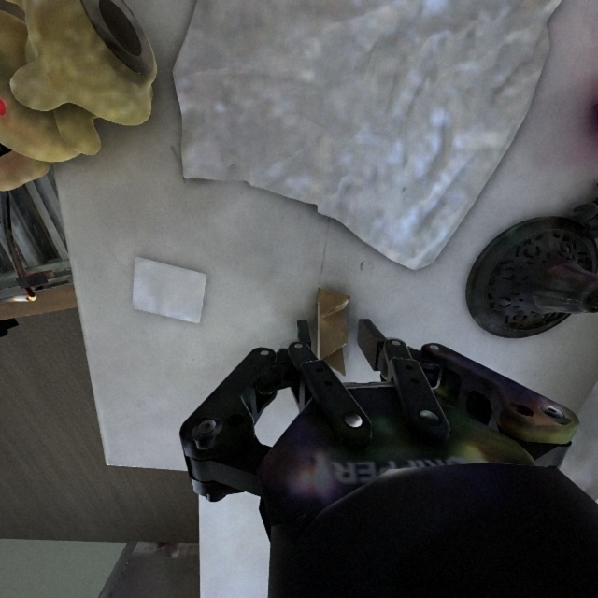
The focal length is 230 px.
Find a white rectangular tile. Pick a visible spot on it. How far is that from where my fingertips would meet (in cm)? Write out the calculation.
Where the fingertips would meet: pixel (332, 330), depth: about 17.4 cm
White rectangular tile: pixel (184, 297), depth: about 17.1 cm
Forward = object depth - fingertip depth = 17.1 - 17.4 = -0.3 cm
Right of the fingertips: about -11.1 cm
Down from the fingertips: about -2.5 cm
Straight-line distance = sqrt(forward^2 + right^2 + down^2) = sqrt((-0.3)^2 + (-11.1)^2 + (-2.5)^2) = 11.4 cm
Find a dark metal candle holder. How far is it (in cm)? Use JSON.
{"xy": [548, 293], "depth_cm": 14.7}
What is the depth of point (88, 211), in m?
0.155
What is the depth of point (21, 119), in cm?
10.6
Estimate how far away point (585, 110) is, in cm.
14.2
